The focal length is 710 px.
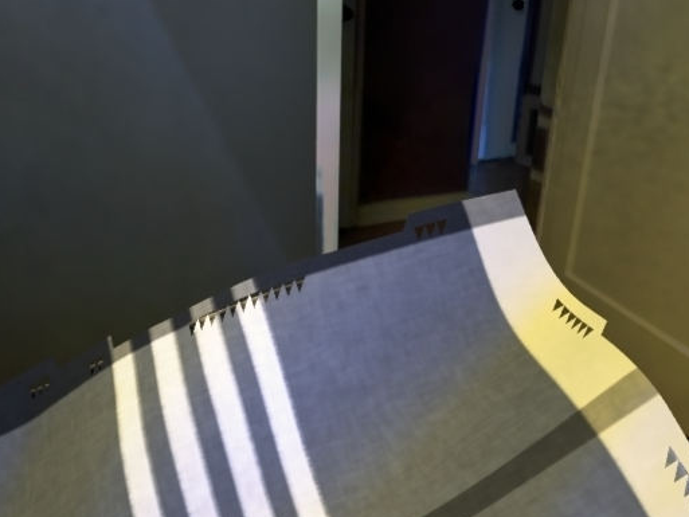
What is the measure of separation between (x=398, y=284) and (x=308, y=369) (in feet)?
0.105

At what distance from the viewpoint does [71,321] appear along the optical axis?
65.76 inches

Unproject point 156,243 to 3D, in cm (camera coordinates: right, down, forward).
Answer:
(-45.0, -3.3, 169.8)

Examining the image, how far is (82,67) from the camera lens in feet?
4.896

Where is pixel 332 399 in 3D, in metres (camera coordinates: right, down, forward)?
(-0.003, 0.034, 0.169)

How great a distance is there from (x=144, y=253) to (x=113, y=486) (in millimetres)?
1596

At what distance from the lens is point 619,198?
6.357 ft

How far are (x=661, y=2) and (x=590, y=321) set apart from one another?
1.836 meters

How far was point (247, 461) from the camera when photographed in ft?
0.524

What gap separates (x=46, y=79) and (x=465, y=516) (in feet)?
5.019

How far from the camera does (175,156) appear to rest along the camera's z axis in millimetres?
1645

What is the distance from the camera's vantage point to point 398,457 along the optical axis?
16.3cm

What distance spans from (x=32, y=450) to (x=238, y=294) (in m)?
0.065

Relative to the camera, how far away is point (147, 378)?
0.167 metres

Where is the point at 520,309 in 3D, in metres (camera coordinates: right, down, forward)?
(0.046, 0.014, 0.183)

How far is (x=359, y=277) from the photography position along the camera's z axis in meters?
0.177

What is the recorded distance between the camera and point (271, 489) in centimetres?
15.9
